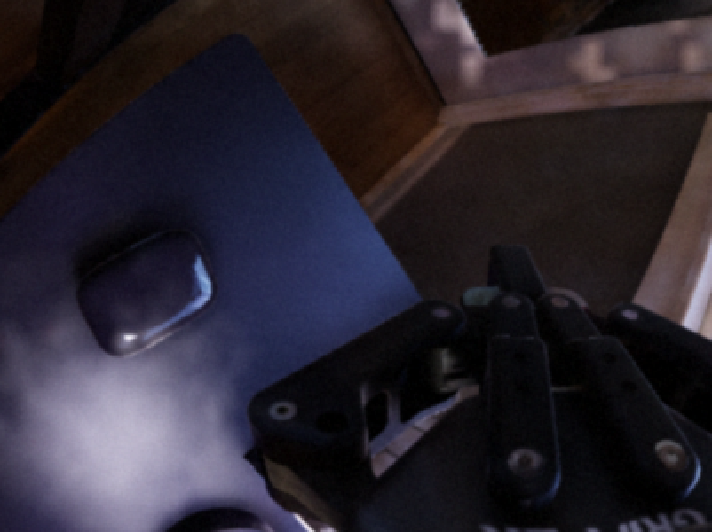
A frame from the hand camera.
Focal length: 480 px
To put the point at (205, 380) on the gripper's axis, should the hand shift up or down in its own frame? down
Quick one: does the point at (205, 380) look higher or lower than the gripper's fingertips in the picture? lower
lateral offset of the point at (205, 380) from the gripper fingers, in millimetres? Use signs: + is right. -185
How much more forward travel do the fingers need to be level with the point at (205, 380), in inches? 4.0
